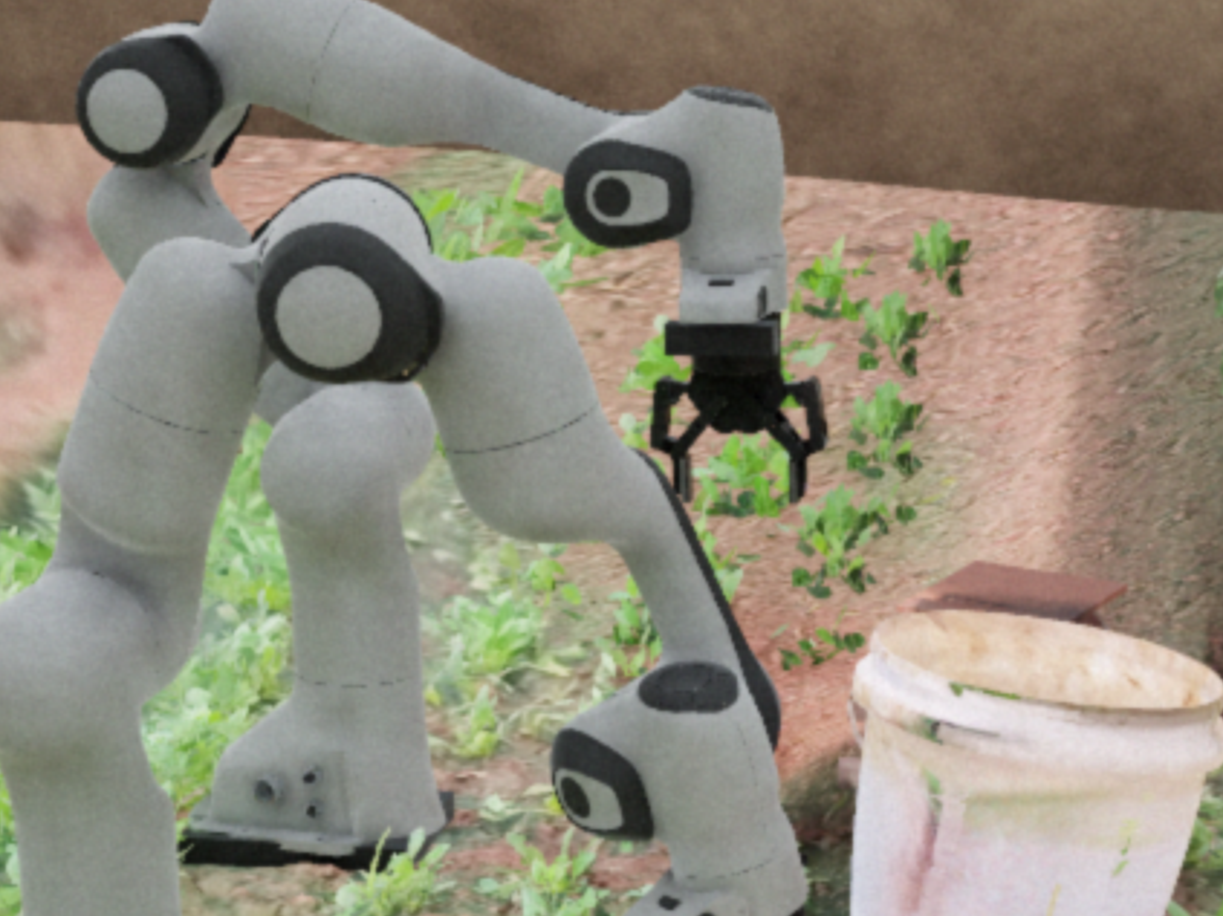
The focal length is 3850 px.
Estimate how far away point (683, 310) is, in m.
3.100
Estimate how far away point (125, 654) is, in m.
2.598
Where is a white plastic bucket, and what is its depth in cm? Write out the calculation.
Location: (1082, 767)
Opposite edges: (856, 803), (1188, 845)
Apparent span = sqrt((1188 - 856)^2 + (845 - 803)^2) = 335 px
Real span: about 23.9 cm
Distance from the camera = focal length * real span / apparent span = 3850 * 23.9 / 335 = 274.7 cm
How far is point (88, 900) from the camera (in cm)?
266.9
